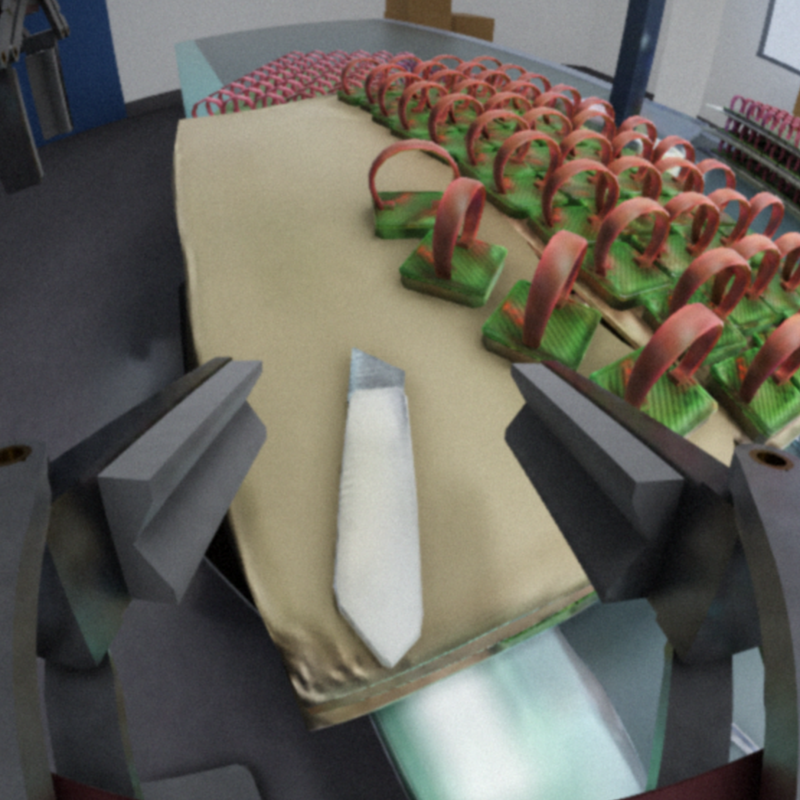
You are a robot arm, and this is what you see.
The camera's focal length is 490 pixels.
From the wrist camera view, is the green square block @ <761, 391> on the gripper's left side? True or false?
False.
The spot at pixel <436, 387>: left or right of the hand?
Right, that's it.
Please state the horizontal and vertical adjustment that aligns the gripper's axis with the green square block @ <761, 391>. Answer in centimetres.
Move 16.6 cm to the right and 1.4 cm down.
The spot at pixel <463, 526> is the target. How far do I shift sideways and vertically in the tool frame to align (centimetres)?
In the gripper frame, pointing the fingers straight at the spot at pixel <463, 526> calls for a shift of 2.4 cm to the right and 4.6 cm down.
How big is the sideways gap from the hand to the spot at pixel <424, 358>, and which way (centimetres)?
1.6 cm to the right.
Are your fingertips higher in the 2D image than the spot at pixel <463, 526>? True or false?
True.
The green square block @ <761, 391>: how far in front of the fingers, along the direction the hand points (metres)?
0.047 m ahead.
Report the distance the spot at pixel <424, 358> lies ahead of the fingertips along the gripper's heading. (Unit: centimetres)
Around 7.4 cm to go.
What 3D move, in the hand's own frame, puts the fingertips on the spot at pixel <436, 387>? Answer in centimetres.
The TCP reaches the spot at pixel <436, 387> after a tool-frame translation of 2.0 cm to the right, 1.6 cm down and 6.1 cm forward.
